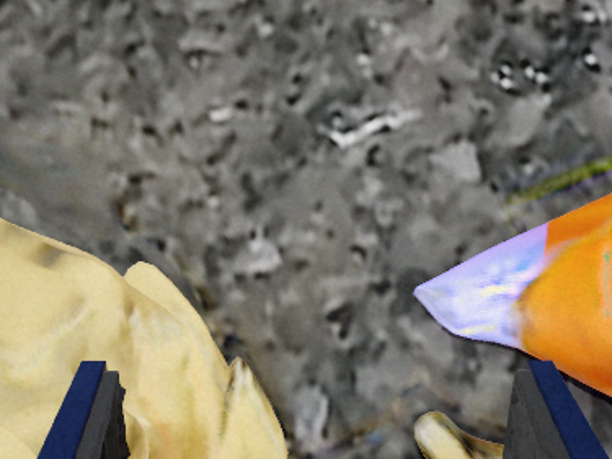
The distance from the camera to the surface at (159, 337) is 19.7 cm.
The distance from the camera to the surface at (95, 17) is 25.3 cm.
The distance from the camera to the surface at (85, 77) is 24.6 cm.
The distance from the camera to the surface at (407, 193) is 22.7 cm.
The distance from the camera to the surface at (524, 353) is 21.0 cm.
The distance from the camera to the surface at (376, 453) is 20.4 cm.
